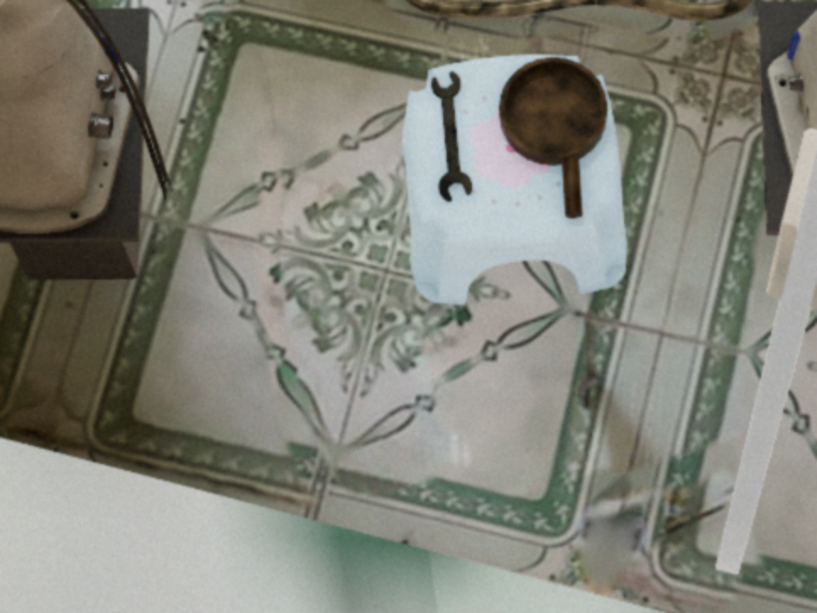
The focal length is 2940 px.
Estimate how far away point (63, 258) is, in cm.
300.6
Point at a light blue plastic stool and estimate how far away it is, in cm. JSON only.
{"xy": [474, 232], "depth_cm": 294.8}
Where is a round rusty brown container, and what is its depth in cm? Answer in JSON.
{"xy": [543, 102], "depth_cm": 299.4}
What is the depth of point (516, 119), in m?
2.99
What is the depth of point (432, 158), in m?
2.98
